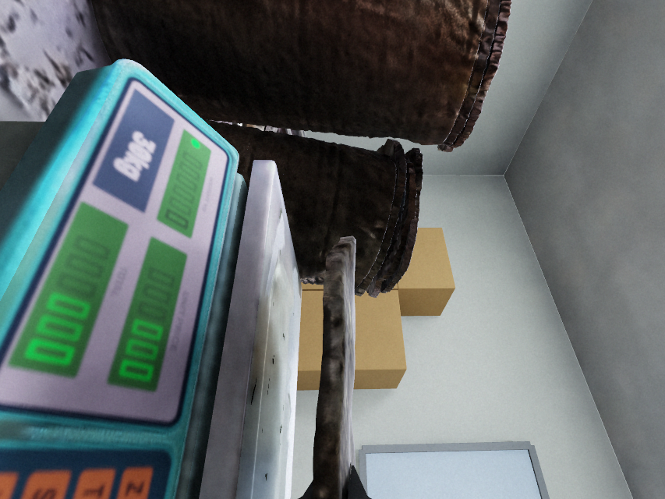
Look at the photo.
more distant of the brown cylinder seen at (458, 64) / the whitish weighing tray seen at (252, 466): The brown cylinder.
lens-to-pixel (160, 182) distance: 200 mm.
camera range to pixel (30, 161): 169 mm.
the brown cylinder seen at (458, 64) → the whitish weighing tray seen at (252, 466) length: 356 mm.
